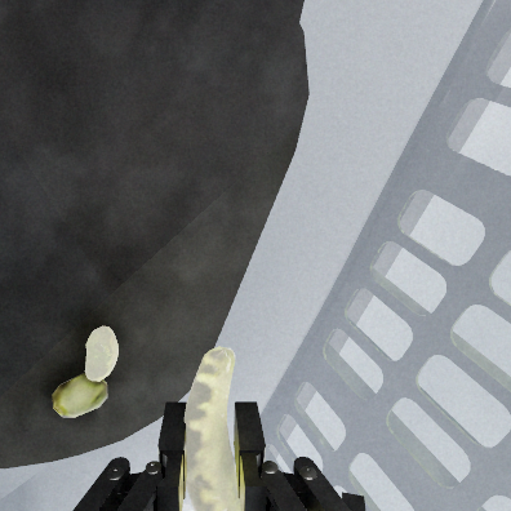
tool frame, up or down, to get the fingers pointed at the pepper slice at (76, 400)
down
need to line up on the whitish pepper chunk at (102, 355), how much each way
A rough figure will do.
left by 0.04 metres, up by 0.00 metres
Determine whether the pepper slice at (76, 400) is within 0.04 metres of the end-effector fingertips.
no
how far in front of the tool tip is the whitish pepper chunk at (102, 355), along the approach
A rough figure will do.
0.04 metres
